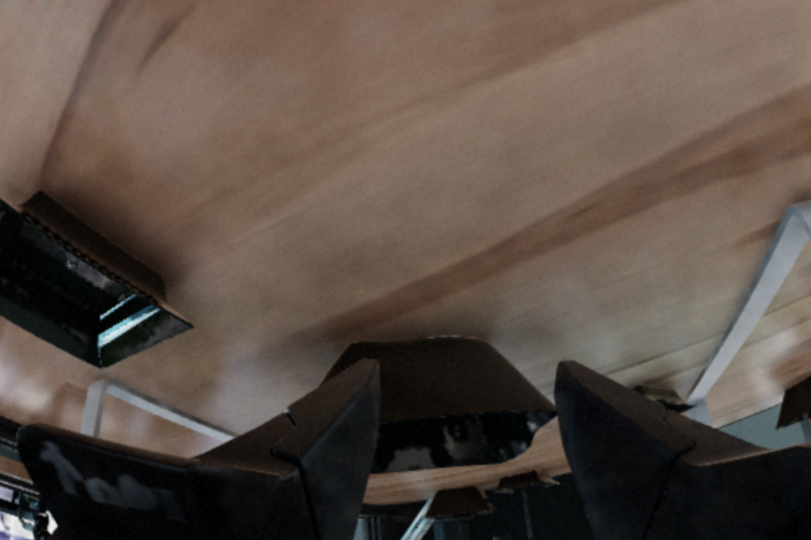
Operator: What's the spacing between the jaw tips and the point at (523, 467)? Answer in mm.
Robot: around 373 mm
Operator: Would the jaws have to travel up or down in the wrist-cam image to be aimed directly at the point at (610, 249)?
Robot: up
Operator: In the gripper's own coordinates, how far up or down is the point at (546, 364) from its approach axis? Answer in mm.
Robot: 35 mm down
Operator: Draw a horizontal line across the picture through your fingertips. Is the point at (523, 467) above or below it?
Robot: below
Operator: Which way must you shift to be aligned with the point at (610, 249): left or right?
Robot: right
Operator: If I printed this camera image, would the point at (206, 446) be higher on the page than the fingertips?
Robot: no
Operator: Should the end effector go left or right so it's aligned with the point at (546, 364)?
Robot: right
